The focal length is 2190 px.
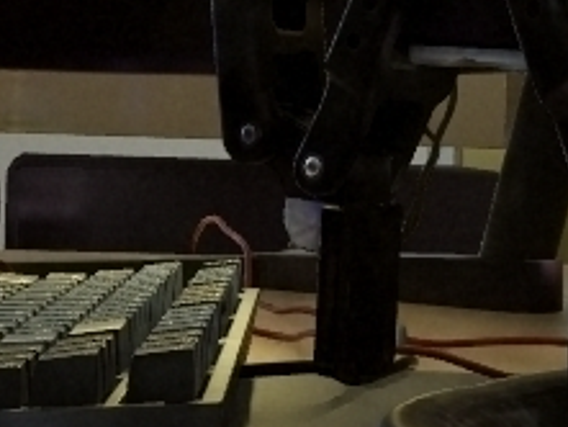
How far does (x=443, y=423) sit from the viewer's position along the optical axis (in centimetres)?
41.2

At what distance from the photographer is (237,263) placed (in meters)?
0.873

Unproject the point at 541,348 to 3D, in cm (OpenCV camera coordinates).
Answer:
(11.5, 6.1, 98.2)

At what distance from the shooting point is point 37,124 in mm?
2169

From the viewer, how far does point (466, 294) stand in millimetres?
1164

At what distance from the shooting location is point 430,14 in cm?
45.2

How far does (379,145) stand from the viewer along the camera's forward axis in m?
0.484

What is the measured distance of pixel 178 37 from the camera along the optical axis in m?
1.263

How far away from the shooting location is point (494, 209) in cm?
115.8

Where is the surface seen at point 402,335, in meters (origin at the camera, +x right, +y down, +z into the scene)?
(0.050, 0.051, 0.923)

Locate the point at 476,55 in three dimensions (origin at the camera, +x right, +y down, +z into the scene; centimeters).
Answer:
(3.9, -3.2, 44.6)

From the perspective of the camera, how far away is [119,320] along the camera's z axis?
0.636 metres
